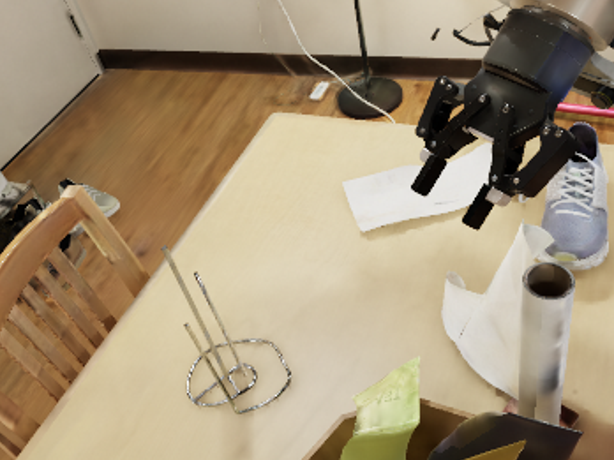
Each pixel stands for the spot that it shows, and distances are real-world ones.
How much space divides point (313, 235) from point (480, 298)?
0.352 m

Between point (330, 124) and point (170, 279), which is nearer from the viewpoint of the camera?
point (170, 279)

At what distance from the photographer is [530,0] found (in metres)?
0.516

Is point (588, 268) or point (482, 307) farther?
point (588, 268)

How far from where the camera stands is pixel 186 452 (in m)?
0.877

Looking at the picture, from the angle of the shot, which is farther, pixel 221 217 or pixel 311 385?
pixel 221 217

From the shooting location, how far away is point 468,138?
58.2 centimetres

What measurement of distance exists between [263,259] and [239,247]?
0.059m

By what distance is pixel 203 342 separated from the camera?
1001mm

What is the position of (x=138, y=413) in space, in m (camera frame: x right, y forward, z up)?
(-0.238, 0.934, -0.258)

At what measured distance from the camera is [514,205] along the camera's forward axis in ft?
3.537

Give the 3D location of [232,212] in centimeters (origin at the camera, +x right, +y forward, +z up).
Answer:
(-13.8, 120.3, 3.3)

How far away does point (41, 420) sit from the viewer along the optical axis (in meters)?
1.902

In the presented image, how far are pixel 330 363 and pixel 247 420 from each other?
0.449 ft

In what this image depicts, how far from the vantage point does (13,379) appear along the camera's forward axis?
2.029m

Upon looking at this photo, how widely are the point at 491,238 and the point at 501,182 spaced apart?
52.1cm

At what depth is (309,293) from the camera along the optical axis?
1029mm
